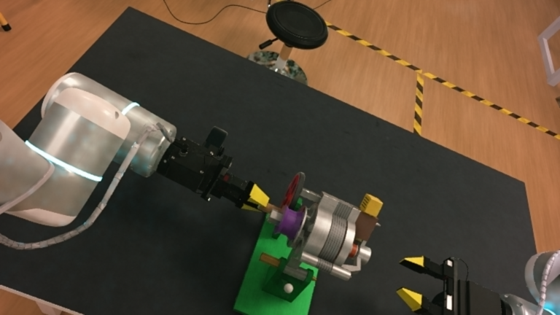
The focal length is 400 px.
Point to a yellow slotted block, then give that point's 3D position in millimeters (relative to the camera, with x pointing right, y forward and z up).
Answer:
(372, 207), at (147, 631, -79)

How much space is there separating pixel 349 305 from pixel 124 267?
42.6 cm

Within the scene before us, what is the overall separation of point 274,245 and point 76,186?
0.395 meters

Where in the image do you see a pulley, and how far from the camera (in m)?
(289, 224), 0.624 m

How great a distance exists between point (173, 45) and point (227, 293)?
0.632m

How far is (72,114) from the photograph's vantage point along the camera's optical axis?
495mm

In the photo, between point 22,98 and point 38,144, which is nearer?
point 38,144

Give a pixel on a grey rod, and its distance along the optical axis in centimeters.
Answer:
(311, 195), 63.3 centimeters

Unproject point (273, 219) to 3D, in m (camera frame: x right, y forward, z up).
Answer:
(-0.010, 0.631, -0.099)

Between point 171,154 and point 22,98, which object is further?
point 22,98

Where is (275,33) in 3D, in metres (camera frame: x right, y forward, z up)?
(-0.019, 1.833, 0.571)

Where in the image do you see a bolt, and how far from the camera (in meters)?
[275,262], 0.667 meters

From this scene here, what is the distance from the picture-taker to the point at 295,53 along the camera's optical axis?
93.32 inches

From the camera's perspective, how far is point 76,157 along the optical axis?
1.630 feet

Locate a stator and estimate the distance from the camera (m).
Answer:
(328, 250), 0.606 m

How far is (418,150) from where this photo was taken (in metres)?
1.090

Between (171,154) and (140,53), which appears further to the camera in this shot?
(140,53)

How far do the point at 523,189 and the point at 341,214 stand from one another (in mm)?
788

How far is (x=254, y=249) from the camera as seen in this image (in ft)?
2.502

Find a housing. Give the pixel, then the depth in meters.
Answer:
(356, 219), 0.636 meters

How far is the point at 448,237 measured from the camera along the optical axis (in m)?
0.951

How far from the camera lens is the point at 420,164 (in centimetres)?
106.1

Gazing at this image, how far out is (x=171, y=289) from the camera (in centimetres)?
68.6
